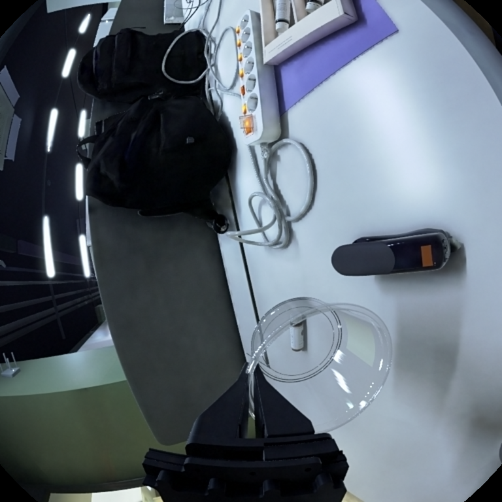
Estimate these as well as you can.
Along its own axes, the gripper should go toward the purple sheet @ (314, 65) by 3.7 inches right and 14.2 inches up.
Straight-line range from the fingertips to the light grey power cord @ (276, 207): 11.0 inches.
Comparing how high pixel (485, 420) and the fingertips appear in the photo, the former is lower.
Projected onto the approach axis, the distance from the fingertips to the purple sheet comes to 3.3 inches.
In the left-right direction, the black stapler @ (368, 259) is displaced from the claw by 4.4 inches right.
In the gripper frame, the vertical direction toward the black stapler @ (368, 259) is up.
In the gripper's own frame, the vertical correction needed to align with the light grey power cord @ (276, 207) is 6.6 inches up.
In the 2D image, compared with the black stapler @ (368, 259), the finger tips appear lower.
